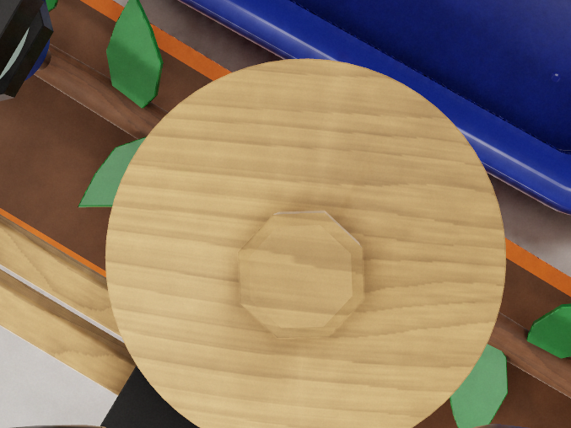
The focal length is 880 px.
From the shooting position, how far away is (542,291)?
309mm

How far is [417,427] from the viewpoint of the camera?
312 millimetres

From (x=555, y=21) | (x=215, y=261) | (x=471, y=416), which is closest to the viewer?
(x=215, y=261)

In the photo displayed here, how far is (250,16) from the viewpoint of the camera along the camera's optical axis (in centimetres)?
32.7

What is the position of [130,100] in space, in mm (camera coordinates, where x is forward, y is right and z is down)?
(283, -49, -36)

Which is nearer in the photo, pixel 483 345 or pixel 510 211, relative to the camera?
pixel 483 345

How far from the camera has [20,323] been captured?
180 mm

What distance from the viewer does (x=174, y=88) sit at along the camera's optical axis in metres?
0.314

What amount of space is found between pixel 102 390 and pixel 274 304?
0.268 m

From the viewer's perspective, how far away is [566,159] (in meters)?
0.337

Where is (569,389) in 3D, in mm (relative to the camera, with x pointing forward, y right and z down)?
(278, 91, 57)

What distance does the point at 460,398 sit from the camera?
0.903 feet

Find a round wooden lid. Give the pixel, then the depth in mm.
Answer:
[350, 226], 127 mm

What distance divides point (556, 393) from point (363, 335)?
204 mm

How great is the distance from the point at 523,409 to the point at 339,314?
22.1 centimetres

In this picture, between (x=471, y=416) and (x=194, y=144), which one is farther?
(x=471, y=416)

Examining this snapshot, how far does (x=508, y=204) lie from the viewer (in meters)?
0.353

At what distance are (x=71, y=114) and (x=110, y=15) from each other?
38mm
